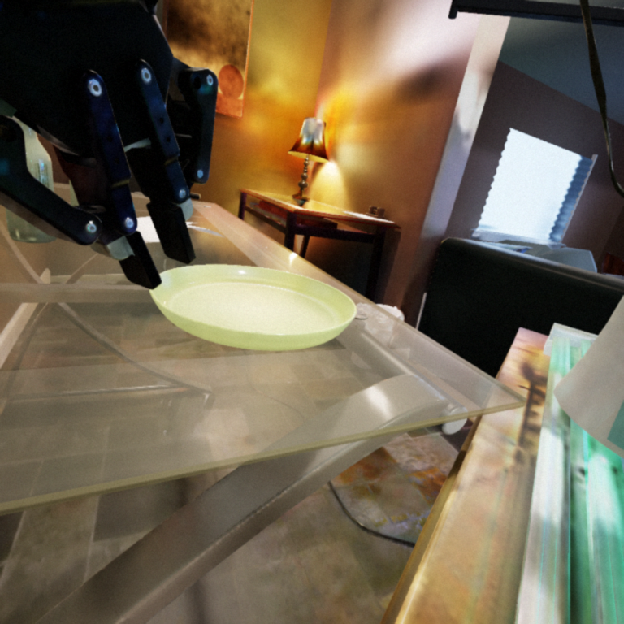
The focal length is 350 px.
| depth reading for the green plate seen at x=212, y=309 | 312 millimetres |
| true distance point x=236, y=305 to point x=142, y=63 | 208 millimetres |
| camera-to-point x=177, y=517 distance | 229 millimetres |
| depth at point x=165, y=529 | 226 millimetres |
| point-to-point distance point x=29, y=3–the green plate seen at x=212, y=309 | 222 millimetres |
| point x=142, y=63 depth from viewpoint | 151 millimetres |
| point x=29, y=3 camera range | 113 millimetres |
